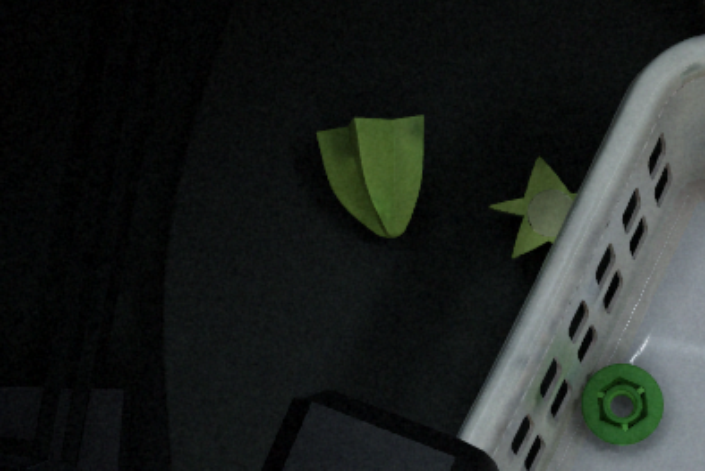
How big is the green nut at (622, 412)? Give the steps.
Physical span ≈ 3.4 cm
Opposite edges: (622, 363), (622, 445)
Span in the image = 445 − 363 = 82 px
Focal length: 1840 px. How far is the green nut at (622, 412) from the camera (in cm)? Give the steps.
Depth = focal length × physical span / span in the image = 1840 × 3.4 / 82 = 76.3 cm
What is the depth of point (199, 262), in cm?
81.2
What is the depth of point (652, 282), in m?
0.796
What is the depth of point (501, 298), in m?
0.802
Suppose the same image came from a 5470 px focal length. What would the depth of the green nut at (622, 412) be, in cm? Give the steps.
Depth = focal length × physical span / span in the image = 5470 × 3.4 / 82 = 226.8 cm
